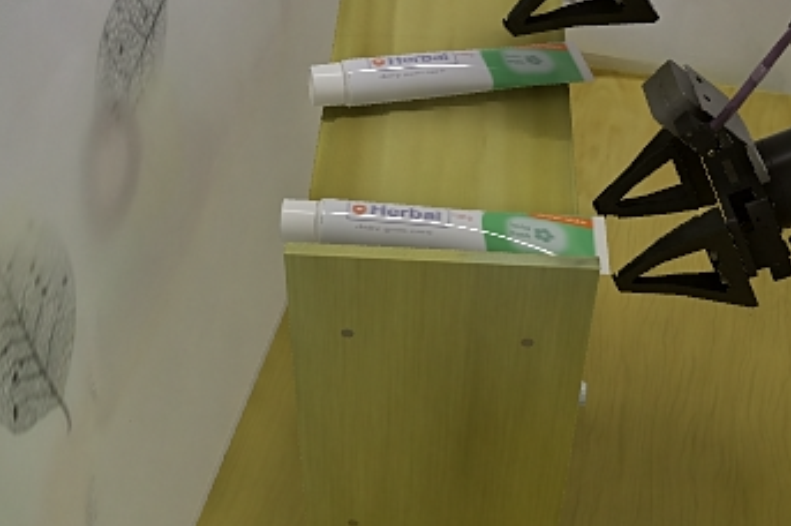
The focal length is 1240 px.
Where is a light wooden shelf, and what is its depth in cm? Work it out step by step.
Location: (420, 439)
Endpoints: (299, 446), (571, 446)
Apparent size = 571 − 299 = 272 px
Actual size ≈ 15.0 cm
Distance = focal length × actual size ÷ apparent size = 1240 × 15.0 ÷ 272 = 68.4 cm
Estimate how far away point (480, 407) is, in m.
0.66
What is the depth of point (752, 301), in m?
0.74
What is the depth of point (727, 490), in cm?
95.7
